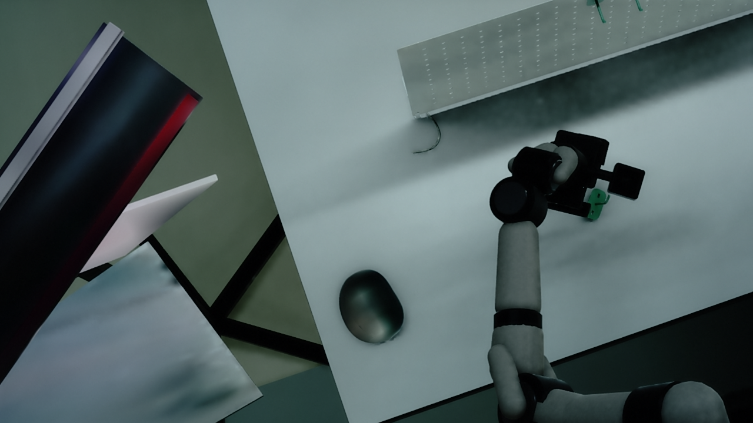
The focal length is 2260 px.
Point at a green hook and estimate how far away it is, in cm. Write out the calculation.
Location: (596, 203)
Edge pixels: (589, 217), (602, 191)
Apparent size = √((602 − 589)² + (217 − 191)²) = 29 px
Physical size ≈ 4.4 cm
Distance = focal length × physical size ÷ apparent size = 2260 × 4.4 ÷ 29 = 342.9 cm
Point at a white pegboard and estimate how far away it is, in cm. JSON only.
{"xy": [416, 93], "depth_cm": 316.2}
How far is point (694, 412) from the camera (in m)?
2.652
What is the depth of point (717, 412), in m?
2.661
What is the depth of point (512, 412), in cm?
285.3
